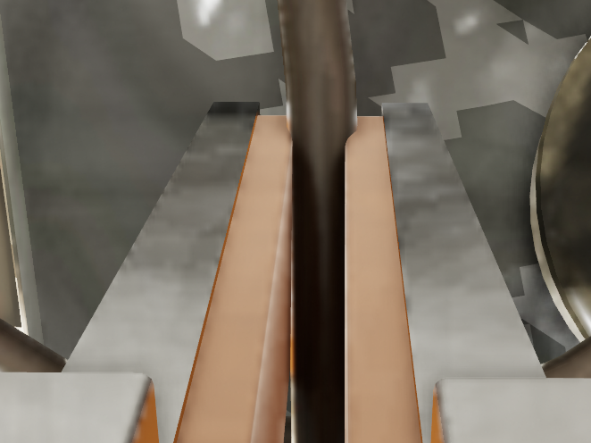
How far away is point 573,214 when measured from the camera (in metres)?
0.143

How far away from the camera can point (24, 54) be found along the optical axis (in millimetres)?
170

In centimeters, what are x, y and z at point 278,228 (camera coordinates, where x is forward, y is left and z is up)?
(5.9, 0.1, 0.0)

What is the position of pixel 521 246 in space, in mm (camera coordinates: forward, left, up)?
(167, -39, -4)

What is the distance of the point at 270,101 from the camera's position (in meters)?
0.169

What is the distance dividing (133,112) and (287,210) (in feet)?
0.347

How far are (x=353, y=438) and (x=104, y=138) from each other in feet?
0.441

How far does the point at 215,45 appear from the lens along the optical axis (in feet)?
0.560

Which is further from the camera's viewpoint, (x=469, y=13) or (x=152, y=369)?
(x=469, y=13)

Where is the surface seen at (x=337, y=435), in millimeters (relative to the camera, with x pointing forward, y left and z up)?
(69, -3, -15)

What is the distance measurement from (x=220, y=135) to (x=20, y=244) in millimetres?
102

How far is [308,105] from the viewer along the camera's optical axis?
7.3cm

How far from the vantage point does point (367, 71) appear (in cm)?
17.4

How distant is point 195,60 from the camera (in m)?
0.170

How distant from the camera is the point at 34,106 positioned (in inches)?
6.65

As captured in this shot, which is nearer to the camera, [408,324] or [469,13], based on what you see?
[408,324]

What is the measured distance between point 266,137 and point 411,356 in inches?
1.24

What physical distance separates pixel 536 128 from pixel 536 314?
0.033 meters

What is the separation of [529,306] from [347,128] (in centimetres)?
10.2

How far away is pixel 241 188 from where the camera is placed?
0.065 metres
